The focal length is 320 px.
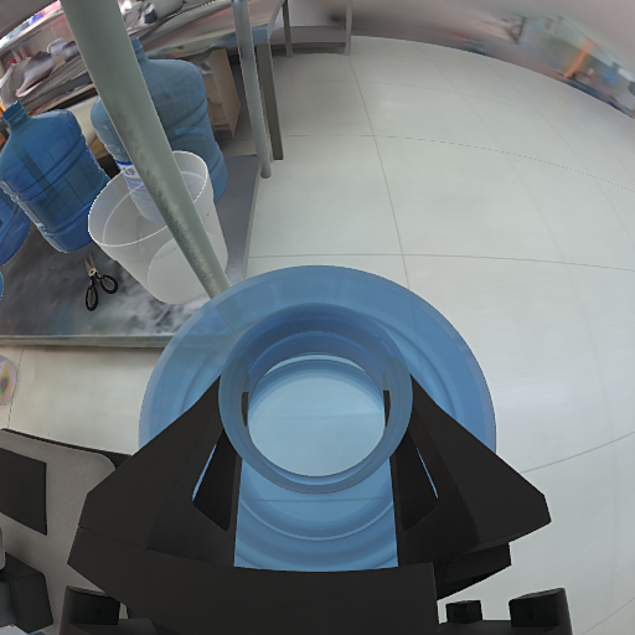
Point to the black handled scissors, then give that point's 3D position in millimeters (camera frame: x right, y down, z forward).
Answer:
(92, 284), at (-582, -85, 669)

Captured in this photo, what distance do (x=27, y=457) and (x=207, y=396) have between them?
2.206 ft

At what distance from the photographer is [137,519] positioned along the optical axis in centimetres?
4.4

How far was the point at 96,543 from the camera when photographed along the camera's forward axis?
0.127 feet

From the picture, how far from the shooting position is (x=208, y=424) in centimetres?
7.6

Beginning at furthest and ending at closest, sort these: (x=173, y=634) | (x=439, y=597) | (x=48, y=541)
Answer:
(x=48, y=541) → (x=439, y=597) → (x=173, y=634)

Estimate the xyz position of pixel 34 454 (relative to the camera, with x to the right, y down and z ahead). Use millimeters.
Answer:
(-560, 271, 401)

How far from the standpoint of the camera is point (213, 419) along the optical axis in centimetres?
8.0

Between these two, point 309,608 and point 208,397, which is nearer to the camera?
point 309,608

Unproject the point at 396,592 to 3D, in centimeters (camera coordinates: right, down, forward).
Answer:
(1.3, 4.5, 3.6)

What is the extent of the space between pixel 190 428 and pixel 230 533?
48 millimetres

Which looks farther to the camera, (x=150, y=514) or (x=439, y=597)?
(x=439, y=597)

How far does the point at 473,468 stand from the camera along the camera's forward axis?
2.29 inches

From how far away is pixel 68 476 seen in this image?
0.390 meters

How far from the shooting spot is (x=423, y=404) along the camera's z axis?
0.083 m

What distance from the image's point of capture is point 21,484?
0.363m

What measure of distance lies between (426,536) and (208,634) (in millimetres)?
59
